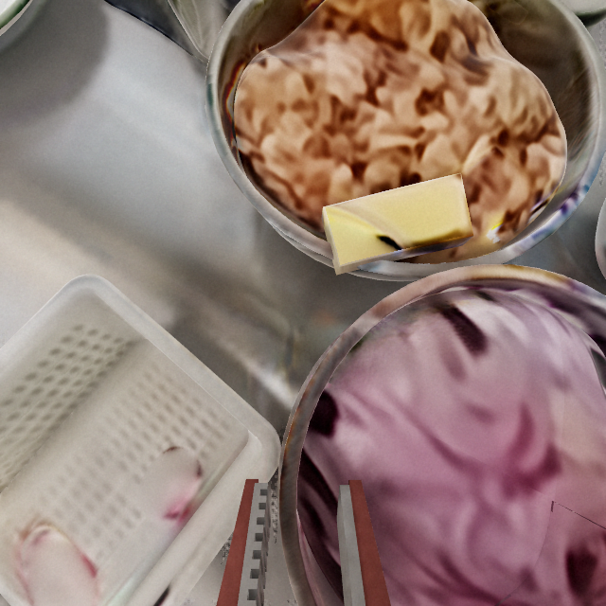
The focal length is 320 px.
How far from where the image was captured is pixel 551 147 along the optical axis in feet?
0.613

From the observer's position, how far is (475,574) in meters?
0.095

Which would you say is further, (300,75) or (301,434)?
(300,75)

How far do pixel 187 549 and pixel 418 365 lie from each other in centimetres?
15.8

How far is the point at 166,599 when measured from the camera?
0.149m

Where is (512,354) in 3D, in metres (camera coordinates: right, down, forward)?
(0.074, 0.018, 0.113)

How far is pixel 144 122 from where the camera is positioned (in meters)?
0.290

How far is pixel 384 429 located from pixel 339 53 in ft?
0.684

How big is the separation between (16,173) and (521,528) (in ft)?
1.323

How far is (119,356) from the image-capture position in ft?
0.783

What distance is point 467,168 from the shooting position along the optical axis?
18.5cm

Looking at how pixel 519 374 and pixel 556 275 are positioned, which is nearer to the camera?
pixel 519 374

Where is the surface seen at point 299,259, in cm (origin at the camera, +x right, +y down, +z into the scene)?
(-0.3, -3.5, 26.1)

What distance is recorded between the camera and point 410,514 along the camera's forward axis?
103 millimetres

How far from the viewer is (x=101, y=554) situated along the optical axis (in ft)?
0.695

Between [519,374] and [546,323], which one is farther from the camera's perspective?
[546,323]

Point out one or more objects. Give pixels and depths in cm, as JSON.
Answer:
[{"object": "yellow butter block", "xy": [418, 227], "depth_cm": 16.6}]
